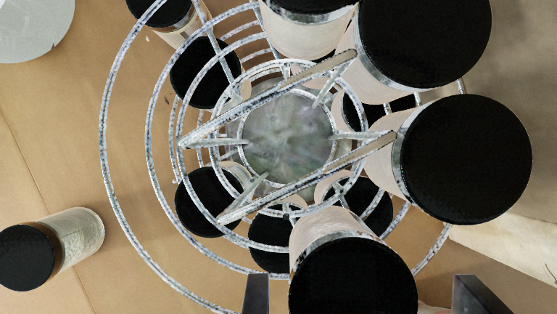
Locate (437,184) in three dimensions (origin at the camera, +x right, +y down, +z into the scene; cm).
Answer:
(5.4, 0.9, 15.7)

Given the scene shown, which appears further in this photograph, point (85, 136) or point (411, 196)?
point (85, 136)

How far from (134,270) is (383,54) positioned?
31.7 centimetres

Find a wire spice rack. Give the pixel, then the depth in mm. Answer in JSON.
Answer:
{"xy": [283, 160], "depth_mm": 383}

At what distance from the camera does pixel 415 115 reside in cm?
15.9

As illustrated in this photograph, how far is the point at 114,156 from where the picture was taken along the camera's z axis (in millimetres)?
393

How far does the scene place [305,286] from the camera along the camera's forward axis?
0.16m

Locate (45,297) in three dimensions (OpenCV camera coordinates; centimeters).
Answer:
(-20.0, 12.0, 39.9)

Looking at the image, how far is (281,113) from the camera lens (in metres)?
0.38

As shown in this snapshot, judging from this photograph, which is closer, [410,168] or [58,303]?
[410,168]

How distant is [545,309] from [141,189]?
1.166 ft

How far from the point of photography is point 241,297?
1.300ft

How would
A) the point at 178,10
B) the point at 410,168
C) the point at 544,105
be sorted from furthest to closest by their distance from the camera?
the point at 178,10
the point at 544,105
the point at 410,168

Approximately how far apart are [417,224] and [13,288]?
1.001 feet

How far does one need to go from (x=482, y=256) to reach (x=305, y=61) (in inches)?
10.63

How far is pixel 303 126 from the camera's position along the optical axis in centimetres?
38.2

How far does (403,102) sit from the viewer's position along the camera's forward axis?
28.3 cm

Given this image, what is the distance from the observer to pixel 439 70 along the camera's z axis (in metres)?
0.15
